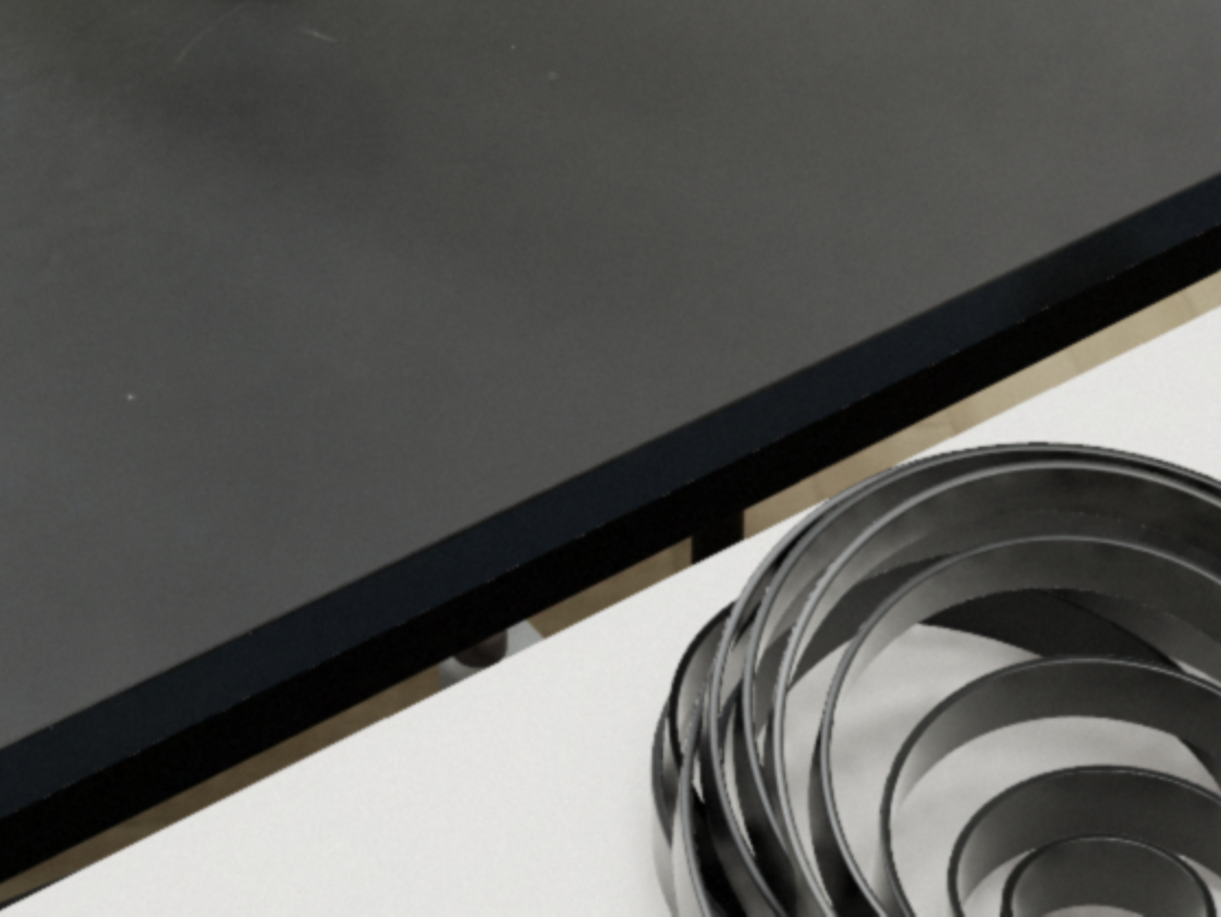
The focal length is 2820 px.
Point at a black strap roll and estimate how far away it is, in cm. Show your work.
Location: (994, 530)
Opposite edges: (1122, 451), (1122, 910)
Span in pixels = 910 - 451 = 459 px
Actual span: about 12.5 cm
Distance = focal length * actual span / span in pixels = 2820 * 12.5 / 459 = 76.8 cm
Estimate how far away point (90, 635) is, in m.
0.814
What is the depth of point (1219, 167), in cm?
107.4
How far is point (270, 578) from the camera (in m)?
0.839
